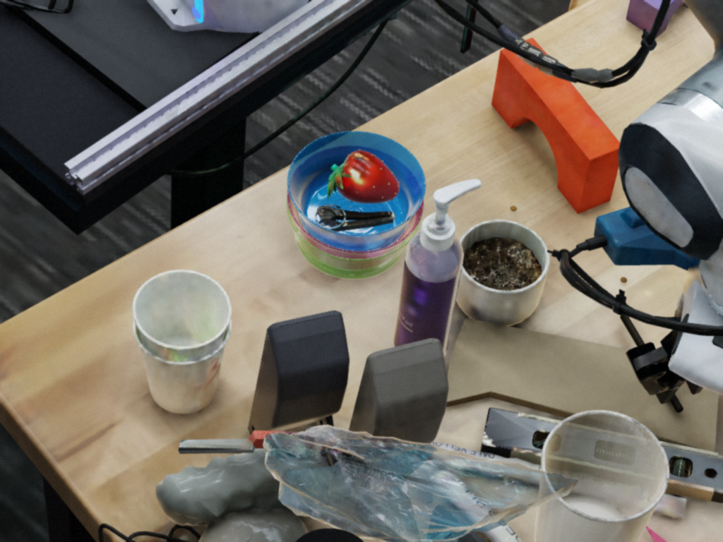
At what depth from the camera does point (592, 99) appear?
207.7 centimetres

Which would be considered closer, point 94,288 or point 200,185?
point 94,288

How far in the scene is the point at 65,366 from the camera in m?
1.852

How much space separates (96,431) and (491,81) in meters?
0.536

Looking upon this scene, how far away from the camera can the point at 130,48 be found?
2098 millimetres

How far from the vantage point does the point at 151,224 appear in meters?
3.181

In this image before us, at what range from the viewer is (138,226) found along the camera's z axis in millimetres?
3176

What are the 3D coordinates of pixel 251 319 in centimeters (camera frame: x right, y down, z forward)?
(-9.5, 4.2, 189.4)

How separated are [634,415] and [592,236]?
202 mm

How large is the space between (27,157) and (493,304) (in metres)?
0.474

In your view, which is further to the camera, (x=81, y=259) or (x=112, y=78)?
(x=81, y=259)

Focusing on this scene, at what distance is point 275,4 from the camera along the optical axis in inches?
83.13

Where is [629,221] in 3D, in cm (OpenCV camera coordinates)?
(20.6, -3.8, 168.7)

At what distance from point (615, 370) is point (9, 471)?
49.86 inches

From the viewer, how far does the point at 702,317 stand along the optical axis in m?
1.625

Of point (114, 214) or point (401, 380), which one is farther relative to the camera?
point (114, 214)

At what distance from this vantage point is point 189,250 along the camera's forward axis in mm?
1936
